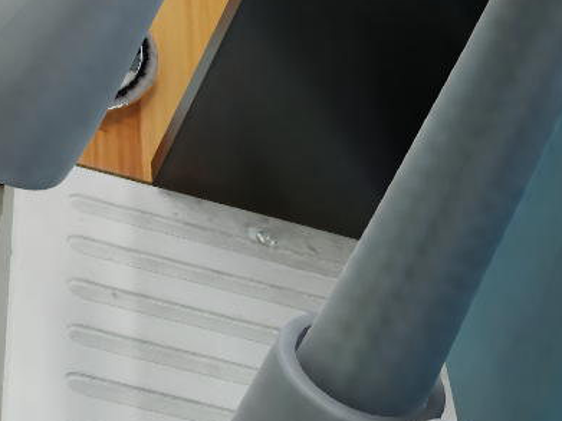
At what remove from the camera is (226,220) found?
1.940ft

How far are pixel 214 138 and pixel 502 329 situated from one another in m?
0.155

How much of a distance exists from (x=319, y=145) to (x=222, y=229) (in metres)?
0.034

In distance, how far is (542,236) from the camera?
438mm

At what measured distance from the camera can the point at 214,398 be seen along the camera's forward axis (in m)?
0.527

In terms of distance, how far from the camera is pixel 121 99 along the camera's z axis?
2.009 ft

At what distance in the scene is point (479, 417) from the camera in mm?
451

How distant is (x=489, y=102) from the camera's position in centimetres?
37.6

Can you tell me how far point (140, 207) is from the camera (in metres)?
0.582

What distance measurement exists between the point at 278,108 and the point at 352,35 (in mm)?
29

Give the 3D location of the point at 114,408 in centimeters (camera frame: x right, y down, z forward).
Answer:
(-3.8, 4.5, 51.0)

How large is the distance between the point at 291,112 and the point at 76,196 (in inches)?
2.34

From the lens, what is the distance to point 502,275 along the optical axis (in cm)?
45.6

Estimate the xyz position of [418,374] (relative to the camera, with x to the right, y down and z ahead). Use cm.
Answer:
(2.5, 3.0, 40.8)

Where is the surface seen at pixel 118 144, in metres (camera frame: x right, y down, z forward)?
(-0.044, -0.018, 0.603)

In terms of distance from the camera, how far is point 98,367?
521mm
